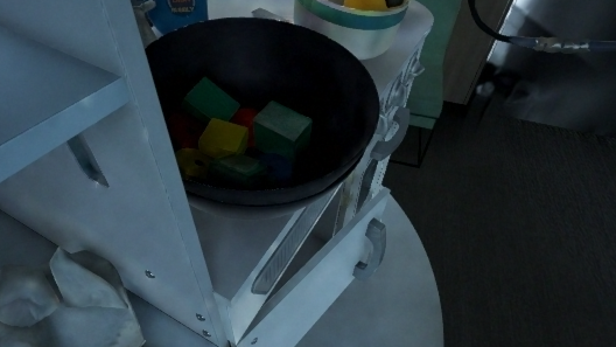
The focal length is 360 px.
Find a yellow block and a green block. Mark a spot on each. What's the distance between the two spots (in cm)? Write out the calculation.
Yellow block: pixel (232, 138), depth ≈ 26.9 cm
Green block: pixel (203, 97), depth ≈ 28.0 cm
Offset in the image plane ≈ 4.1 cm
Depth offset = 28.0 - 26.9 = 1.1 cm
Straight-line distance = √(offset in the image plane² + depth offset²) = √(4.1² + 1.1²) = 4.2 cm
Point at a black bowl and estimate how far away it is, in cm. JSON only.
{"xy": [204, 202], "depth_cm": 20.6}
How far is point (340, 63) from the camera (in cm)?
29.0
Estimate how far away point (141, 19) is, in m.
0.35
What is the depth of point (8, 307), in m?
0.24
